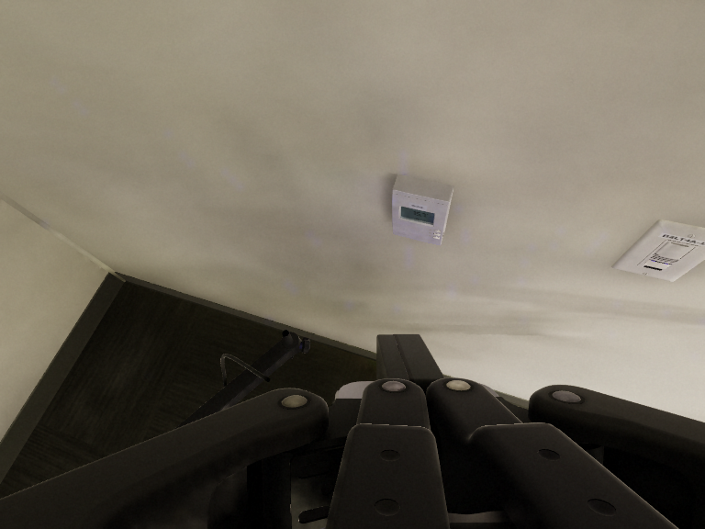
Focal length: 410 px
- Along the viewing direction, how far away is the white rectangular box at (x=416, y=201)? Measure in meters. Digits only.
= 0.534
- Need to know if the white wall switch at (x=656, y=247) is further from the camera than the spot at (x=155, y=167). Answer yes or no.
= no
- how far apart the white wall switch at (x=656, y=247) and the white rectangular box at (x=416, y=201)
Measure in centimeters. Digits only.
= 28.9
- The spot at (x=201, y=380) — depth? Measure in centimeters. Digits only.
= 159.1
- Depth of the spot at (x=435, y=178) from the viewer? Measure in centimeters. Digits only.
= 52.4
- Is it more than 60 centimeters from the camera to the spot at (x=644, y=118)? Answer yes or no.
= no
